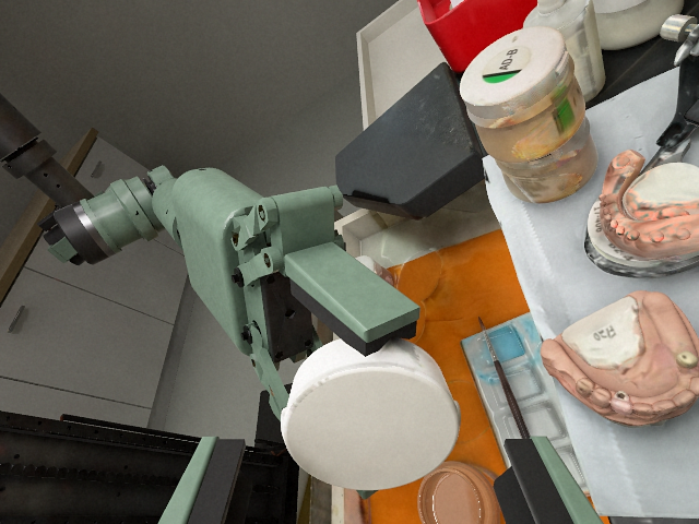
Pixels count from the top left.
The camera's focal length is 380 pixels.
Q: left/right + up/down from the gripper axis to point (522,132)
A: right 9.4 cm; up 7.3 cm
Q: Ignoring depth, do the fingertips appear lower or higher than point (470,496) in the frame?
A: higher
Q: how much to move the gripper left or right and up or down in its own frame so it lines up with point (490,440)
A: right 13.7 cm; down 23.1 cm
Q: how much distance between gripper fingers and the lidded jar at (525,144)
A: 19.0 cm
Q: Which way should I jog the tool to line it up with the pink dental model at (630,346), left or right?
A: right
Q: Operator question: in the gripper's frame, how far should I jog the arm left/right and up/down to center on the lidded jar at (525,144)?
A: right 9.8 cm; up 6.6 cm
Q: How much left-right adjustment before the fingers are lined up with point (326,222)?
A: left 1.7 cm
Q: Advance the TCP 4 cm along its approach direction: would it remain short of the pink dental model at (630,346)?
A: yes
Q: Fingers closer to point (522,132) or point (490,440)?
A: point (522,132)
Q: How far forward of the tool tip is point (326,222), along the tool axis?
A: 5.6 cm
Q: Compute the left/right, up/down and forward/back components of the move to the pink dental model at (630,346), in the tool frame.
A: right 13.1 cm; down 1.7 cm; forward 6.2 cm
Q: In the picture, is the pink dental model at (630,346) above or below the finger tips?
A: above
